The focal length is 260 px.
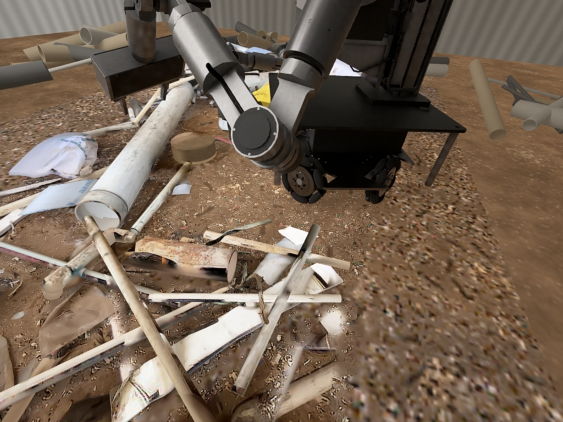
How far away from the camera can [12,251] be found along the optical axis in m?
0.664

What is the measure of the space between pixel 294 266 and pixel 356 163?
0.438m

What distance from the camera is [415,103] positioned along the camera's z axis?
2.530 ft

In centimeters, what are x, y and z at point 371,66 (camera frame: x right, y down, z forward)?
(24.6, -39.5, 70.8)

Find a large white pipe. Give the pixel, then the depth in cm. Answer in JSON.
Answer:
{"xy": [117, 194], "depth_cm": 75.9}

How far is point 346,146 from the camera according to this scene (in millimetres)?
907

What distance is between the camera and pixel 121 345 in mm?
512

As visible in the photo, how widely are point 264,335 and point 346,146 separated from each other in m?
0.665

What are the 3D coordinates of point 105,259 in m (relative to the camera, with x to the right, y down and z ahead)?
(-0.420, 0.115, 0.617)

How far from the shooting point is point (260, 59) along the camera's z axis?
104.3 centimetres

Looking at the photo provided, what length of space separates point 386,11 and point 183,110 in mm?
1147

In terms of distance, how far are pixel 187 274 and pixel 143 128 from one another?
2.416ft

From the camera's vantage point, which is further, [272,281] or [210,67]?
[272,281]

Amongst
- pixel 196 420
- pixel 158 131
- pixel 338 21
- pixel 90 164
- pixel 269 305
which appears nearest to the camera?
pixel 338 21

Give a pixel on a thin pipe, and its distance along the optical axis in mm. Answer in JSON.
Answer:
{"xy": [62, 371], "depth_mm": 467}

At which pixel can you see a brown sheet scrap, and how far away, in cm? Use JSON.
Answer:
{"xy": [92, 300], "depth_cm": 59.9}

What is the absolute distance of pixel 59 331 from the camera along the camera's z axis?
1.765ft

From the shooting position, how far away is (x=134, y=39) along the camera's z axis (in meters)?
0.420

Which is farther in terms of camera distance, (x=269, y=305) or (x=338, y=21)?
(x=269, y=305)

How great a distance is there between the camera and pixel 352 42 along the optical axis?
664 mm
